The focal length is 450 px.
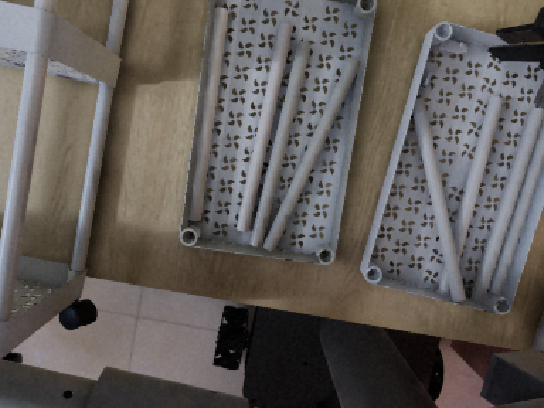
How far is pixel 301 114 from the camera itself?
1.903 feet

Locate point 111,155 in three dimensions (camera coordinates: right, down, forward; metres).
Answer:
(-0.208, -0.063, 0.580)

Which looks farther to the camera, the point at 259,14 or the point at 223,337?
the point at 223,337

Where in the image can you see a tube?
(261,216)

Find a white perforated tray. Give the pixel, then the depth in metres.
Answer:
[349,123], 0.577 metres

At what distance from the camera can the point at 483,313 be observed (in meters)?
0.618

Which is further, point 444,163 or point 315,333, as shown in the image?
point 315,333

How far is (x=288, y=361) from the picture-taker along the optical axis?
1.178 metres

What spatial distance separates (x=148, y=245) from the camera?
59.5cm

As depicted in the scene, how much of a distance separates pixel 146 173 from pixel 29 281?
0.212 m

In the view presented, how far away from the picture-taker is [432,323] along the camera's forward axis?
0.618m

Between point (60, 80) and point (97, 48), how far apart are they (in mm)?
122

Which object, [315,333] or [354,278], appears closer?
[354,278]

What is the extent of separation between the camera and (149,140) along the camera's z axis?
0.579 metres

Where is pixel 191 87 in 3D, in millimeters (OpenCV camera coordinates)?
(-102, -149, 573)

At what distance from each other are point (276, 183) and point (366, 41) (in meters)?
0.206

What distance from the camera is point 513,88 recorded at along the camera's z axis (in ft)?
1.896

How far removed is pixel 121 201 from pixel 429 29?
0.457 m

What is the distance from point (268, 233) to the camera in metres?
0.592
